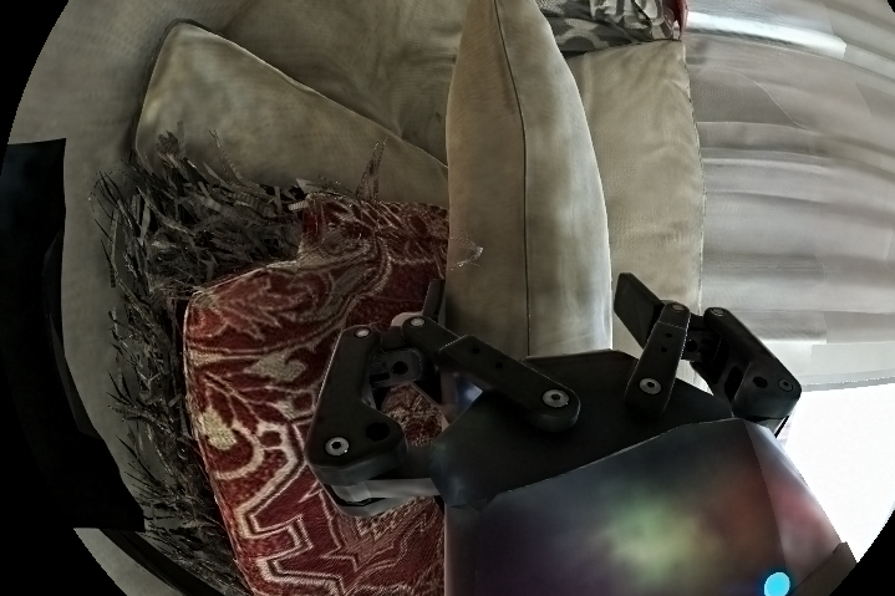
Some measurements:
<question>how far do the fingers have to go forward to get to the spot at pixel (533,54)
I need it in mm. Return JSON.</question>
<answer>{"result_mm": 10}</answer>
<question>does the spot at pixel (544,70) fall within 70 mm of gripper tips
Return JSON.</question>
<answer>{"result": false}</answer>
<question>Is it a move to the right to line the TCP up with the spot at pixel (412,193)? Return JSON.</question>
<answer>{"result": false}</answer>
<question>sideways and vertical correction to aim the gripper at the spot at pixel (533,54) (mm)? Return JSON. Count right and down as positive.</question>
<answer>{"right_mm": 1, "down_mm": -115}</answer>
<question>Find how much the spot at pixel (412,193) is above or below the end effector axis, per the wrist camera. I need it in mm. Return JSON. Count down as positive.</question>
<answer>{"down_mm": -38}</answer>
<question>Question for the scene: gripper goes 100 mm ahead in its facing direction — is the spot at pixel (412,193) still beyond it? Return JSON.</question>
<answer>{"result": false}</answer>
